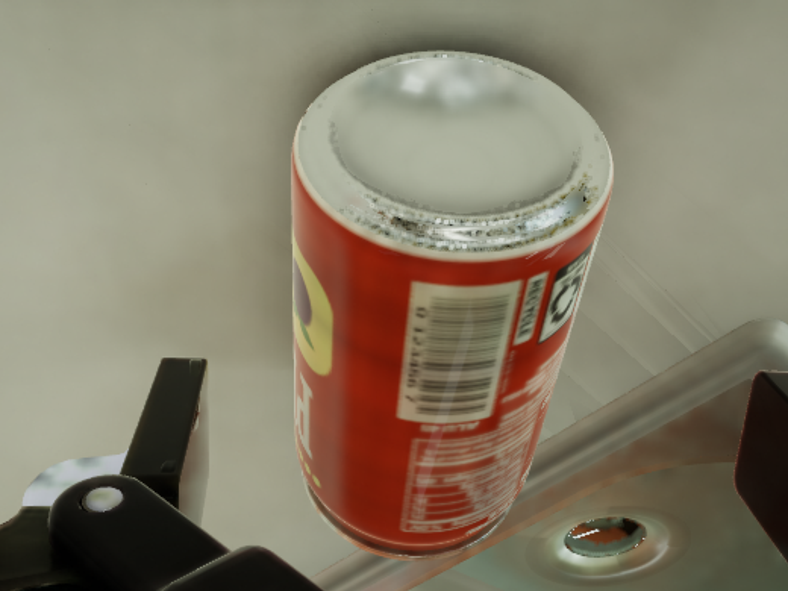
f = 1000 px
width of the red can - 2.1 in
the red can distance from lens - 7.0 in
